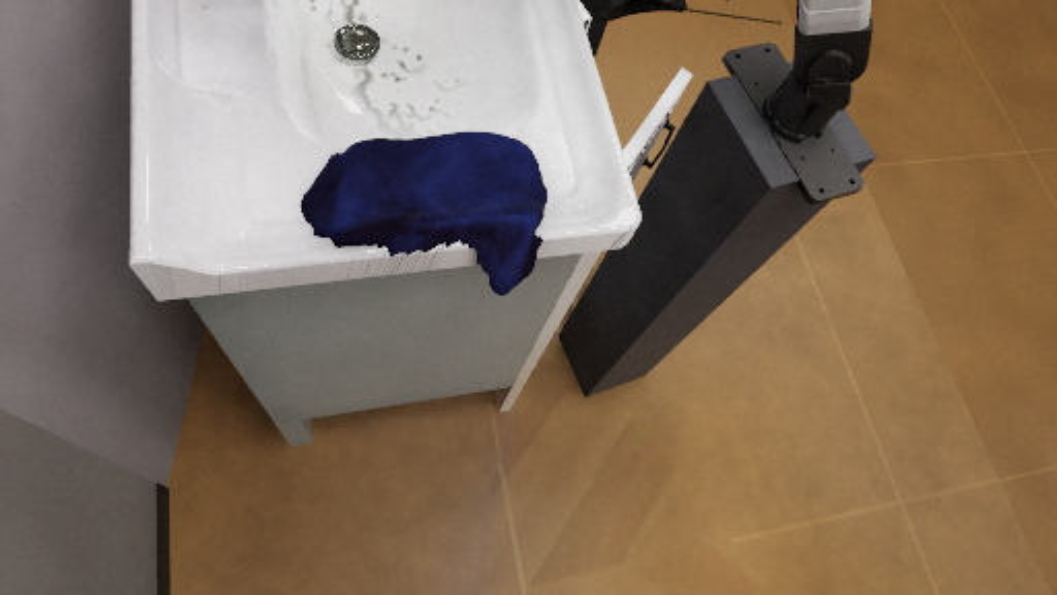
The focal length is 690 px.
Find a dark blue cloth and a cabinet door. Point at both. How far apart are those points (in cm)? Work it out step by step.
Dark blue cloth: pixel (415, 205), depth ~ 63.3 cm
Cabinet door: pixel (638, 145), depth ~ 87.1 cm
Offset across the image ~ 26.7 cm
Depth offset = 87.1 - 63.3 = 23.8 cm
Total distance = sqrt(offset across the image**2 + depth offset**2) = sqrt(26.7**2 + 23.8**2) = 35.8 cm
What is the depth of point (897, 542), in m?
1.375
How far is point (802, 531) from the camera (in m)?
1.350
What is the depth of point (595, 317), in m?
1.208
